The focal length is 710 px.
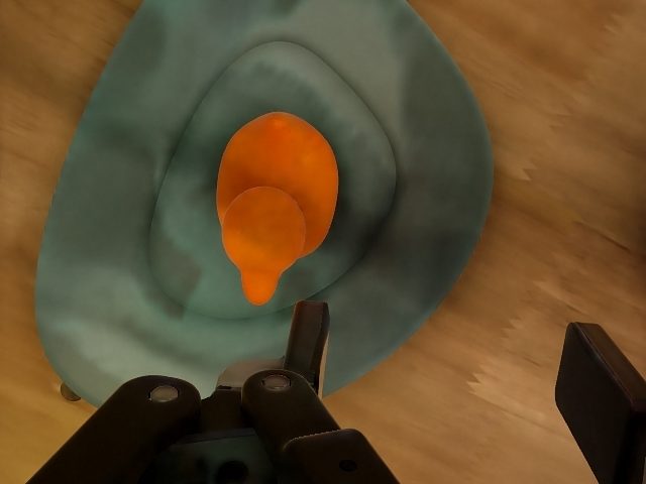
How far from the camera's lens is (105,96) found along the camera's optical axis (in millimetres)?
209

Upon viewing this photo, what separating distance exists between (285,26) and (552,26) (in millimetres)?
83

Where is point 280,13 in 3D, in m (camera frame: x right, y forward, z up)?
(-0.013, 0.210, 0.068)

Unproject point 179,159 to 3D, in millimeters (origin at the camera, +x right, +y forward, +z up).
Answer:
(-47, 233, 27)

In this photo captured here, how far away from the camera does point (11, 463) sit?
10.77 inches

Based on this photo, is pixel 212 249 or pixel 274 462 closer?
pixel 274 462

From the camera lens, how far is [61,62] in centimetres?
22.9

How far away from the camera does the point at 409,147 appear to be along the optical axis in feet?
0.72

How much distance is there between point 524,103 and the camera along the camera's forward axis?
22.7cm

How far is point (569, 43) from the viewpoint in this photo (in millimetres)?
221

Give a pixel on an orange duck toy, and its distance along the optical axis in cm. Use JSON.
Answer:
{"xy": [261, 163], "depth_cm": 20.8}

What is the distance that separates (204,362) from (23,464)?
9.3 centimetres

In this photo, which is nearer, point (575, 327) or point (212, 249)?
point (575, 327)

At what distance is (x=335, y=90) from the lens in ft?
0.74

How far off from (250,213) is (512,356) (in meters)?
0.12

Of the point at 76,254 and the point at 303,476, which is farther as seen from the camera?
the point at 76,254

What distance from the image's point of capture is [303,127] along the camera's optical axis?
20.8cm
